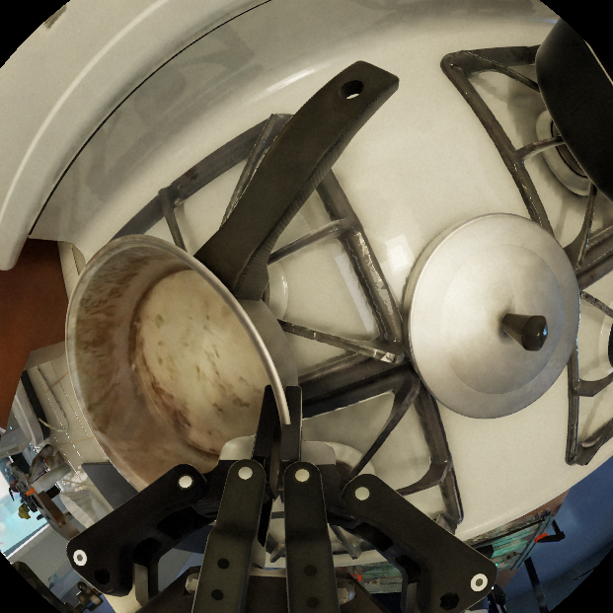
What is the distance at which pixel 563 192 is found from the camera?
0.166 meters

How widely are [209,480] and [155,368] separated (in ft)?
0.444

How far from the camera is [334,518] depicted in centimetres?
6.8

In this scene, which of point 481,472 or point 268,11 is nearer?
point 268,11

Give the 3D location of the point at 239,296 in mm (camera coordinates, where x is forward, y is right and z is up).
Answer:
(106, -27, 4)

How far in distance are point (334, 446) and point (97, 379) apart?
0.227 m

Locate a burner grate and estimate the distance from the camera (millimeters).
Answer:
(578, 385), 155 millimeters

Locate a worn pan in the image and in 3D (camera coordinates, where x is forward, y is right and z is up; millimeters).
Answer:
(152, 392), at (181, -122, -68)

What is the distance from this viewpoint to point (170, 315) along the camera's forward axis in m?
0.166

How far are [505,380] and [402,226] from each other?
0.454ft

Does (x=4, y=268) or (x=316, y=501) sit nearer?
(x=316, y=501)

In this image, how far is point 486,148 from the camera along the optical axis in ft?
0.519

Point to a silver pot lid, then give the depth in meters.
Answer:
(503, 295), 0.148 meters

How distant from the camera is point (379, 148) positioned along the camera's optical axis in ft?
0.586

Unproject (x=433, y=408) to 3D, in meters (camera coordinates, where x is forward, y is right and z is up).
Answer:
(0.189, 0.103, -0.082)

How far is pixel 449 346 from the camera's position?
160 millimetres

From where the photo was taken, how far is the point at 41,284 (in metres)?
0.220

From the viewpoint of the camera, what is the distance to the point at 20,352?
0.170m

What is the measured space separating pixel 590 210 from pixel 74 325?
15.52 inches

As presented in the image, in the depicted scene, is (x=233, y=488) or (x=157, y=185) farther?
(x=157, y=185)
